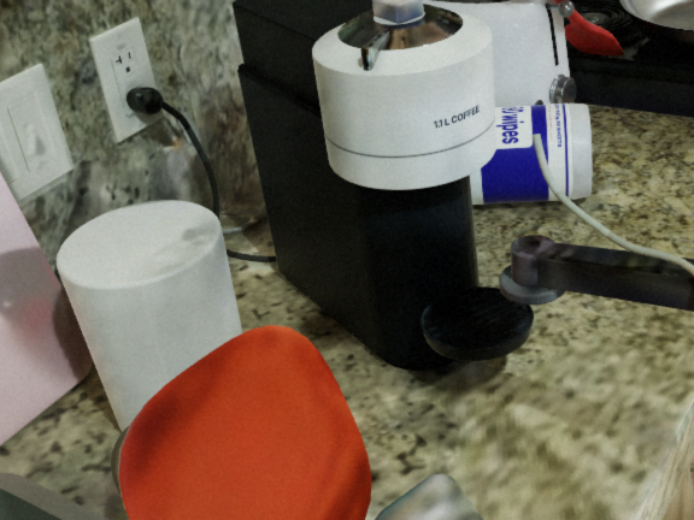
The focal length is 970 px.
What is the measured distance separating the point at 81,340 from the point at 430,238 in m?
0.359

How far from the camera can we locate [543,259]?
24.88 inches

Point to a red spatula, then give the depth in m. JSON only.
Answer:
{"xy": [590, 39], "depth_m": 1.241}

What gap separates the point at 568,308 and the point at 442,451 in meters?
0.222

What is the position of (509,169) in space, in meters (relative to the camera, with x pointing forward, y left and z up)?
(1.045, -0.175, 0.098)

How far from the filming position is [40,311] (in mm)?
899

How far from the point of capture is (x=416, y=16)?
2.393ft

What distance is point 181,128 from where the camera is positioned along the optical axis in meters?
1.099

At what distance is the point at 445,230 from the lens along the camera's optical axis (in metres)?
0.807

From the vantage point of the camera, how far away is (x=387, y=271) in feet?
2.699

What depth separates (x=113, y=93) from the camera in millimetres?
997

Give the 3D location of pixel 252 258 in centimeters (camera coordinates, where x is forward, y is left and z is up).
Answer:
(107.4, 10.4, 0.2)

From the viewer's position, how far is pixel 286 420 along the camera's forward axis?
0.685 metres

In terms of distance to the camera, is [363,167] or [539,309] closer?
[363,167]

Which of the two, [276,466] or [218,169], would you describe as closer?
[276,466]

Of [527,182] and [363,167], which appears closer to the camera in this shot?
[363,167]

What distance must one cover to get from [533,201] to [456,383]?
0.312 metres

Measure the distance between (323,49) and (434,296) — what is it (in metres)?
0.231
